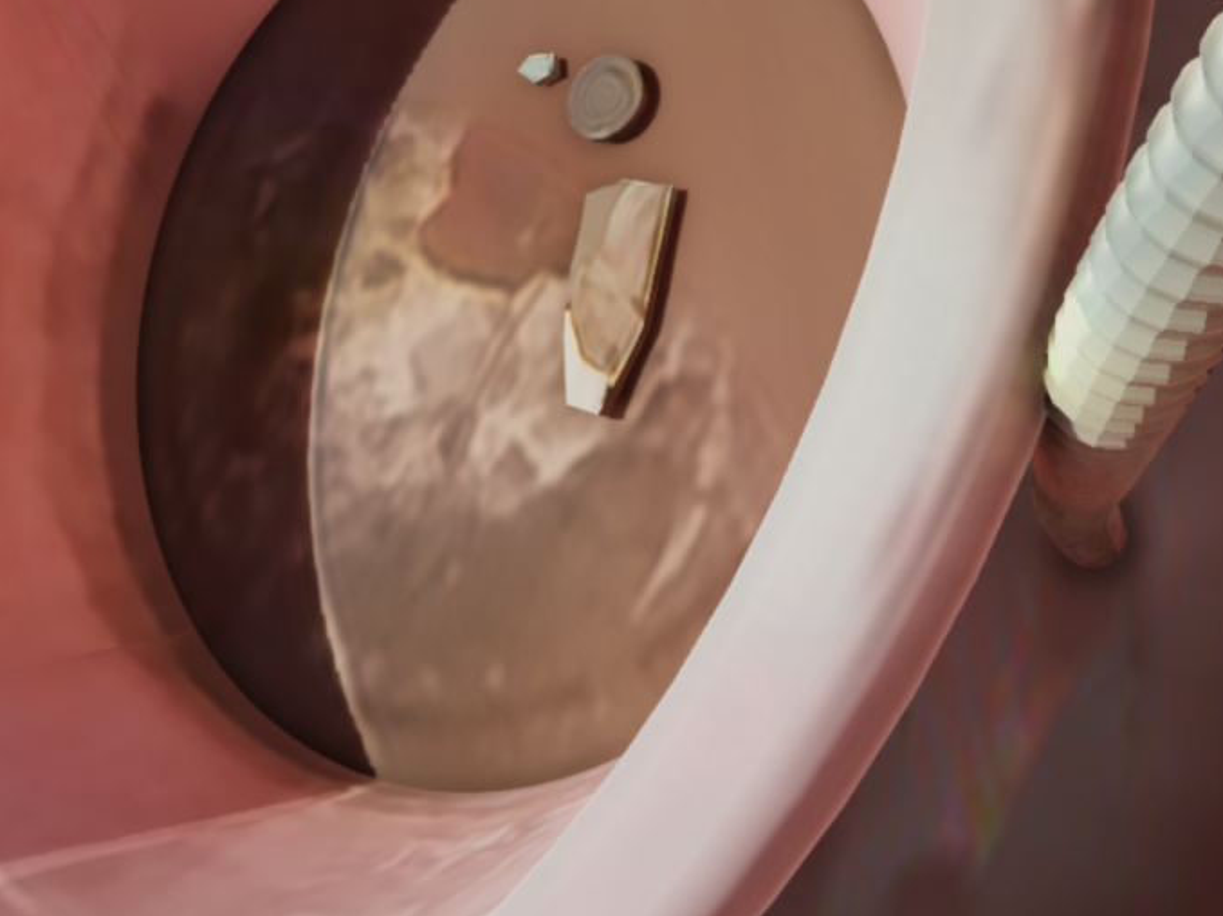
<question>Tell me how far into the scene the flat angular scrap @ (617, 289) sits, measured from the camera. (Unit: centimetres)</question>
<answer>36.2</answer>
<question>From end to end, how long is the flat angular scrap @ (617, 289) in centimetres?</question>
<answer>7.4</answer>
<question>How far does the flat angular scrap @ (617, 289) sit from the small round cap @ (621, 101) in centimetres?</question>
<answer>6.2</answer>
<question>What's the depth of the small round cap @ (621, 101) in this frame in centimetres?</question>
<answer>37.4</answer>
